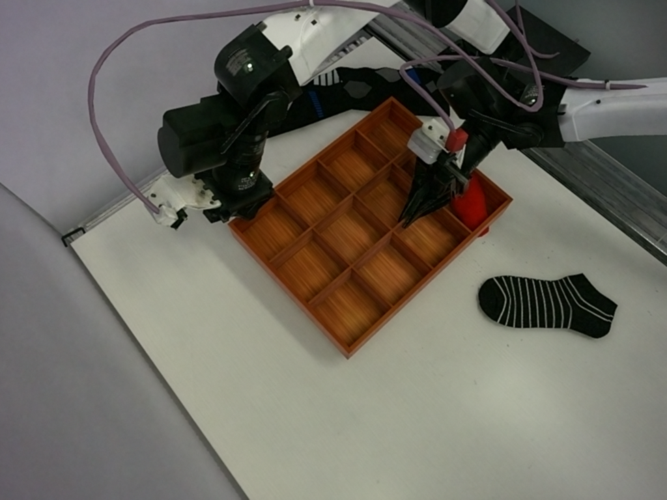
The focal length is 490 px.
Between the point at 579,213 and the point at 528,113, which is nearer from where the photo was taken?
the point at 528,113

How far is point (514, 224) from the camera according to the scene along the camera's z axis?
81.8 centimetres

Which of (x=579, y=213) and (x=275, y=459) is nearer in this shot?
(x=275, y=459)

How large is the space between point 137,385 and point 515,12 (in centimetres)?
95.8

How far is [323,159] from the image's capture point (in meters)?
0.79

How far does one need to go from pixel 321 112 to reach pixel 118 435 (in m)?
0.66

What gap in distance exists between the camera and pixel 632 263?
782 mm

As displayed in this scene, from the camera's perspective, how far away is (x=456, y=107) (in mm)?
657

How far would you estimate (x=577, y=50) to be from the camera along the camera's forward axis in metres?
0.93

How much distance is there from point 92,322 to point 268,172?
0.38 metres

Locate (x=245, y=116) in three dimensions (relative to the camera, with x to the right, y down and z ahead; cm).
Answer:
(-9.7, -14.8, 54.2)

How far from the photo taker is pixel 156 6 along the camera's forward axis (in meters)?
0.69

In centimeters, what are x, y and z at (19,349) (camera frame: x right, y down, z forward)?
(-25.5, 8.1, 39.8)

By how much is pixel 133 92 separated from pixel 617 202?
808mm

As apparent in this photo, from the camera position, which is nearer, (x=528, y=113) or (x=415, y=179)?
(x=528, y=113)

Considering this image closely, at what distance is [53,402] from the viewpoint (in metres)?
0.39

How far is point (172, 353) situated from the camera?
2.465 feet
